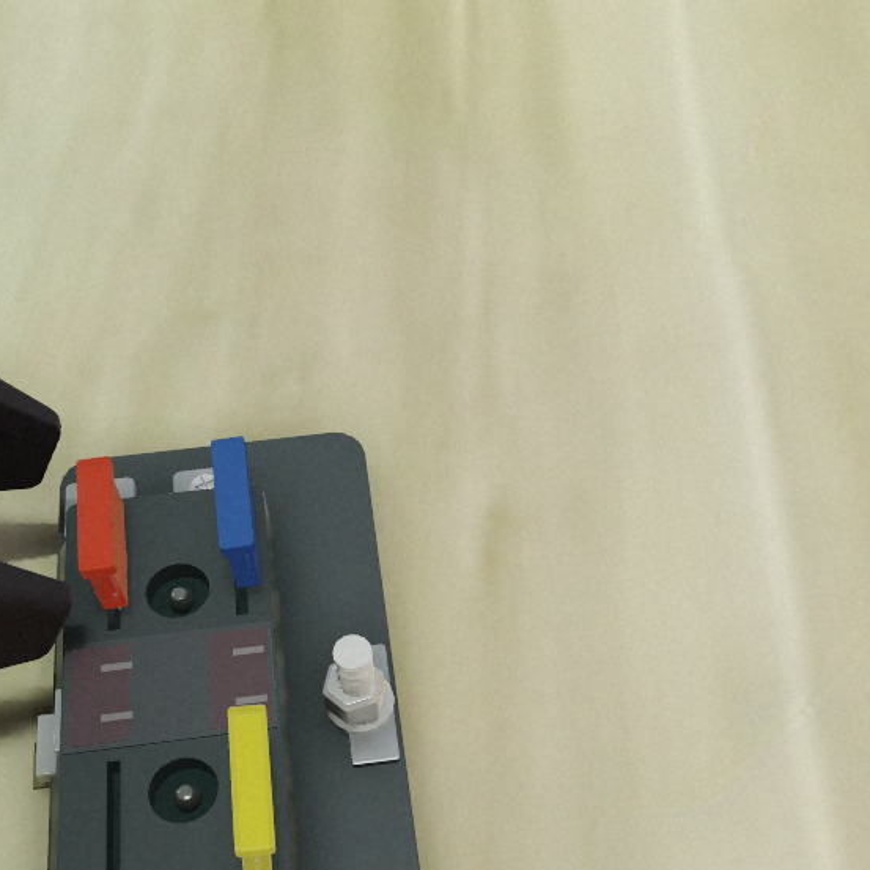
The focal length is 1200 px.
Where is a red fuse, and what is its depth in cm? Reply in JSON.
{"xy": [109, 560], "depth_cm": 14.9}
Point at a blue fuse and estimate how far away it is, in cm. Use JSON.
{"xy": [233, 501], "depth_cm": 15.4}
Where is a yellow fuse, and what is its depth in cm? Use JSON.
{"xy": [250, 743], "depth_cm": 13.7}
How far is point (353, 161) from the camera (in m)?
0.234
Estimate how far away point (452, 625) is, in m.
0.180
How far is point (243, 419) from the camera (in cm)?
20.1
